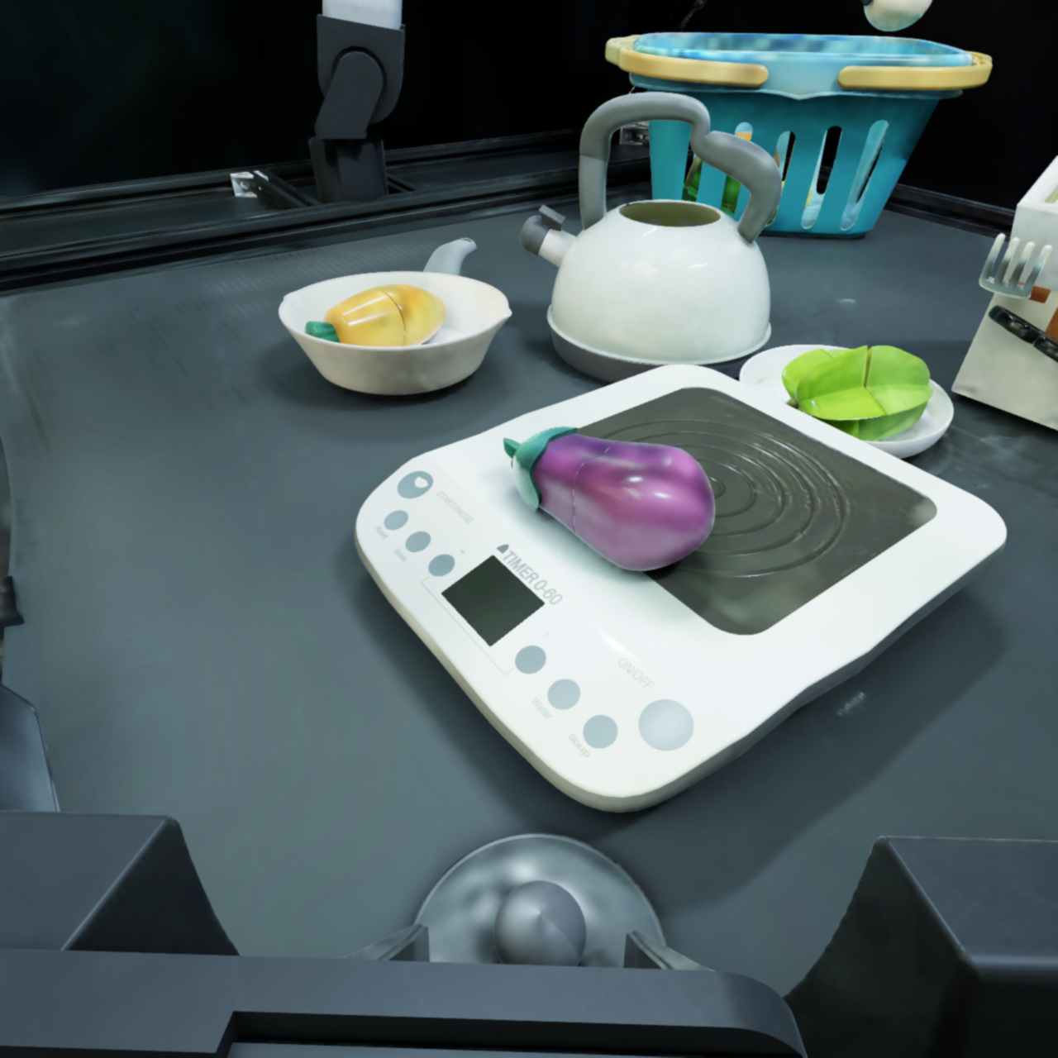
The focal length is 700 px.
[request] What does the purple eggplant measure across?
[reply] 35 millimeters, roughly.
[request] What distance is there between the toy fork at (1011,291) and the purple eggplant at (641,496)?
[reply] I'd say 234 millimeters.
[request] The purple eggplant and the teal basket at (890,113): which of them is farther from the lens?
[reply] The teal basket is further away.
